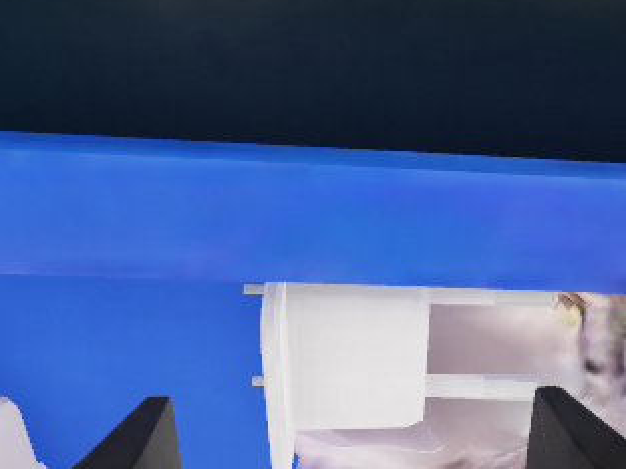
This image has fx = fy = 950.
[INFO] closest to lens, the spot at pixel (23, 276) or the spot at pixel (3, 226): spot at pixel (3, 226)
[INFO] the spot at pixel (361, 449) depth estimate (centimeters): 17.5
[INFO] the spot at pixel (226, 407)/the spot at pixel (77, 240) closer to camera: spot at pixel (77, 240)
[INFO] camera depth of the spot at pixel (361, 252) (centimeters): 11.9
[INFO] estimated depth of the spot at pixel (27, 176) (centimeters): 10.8
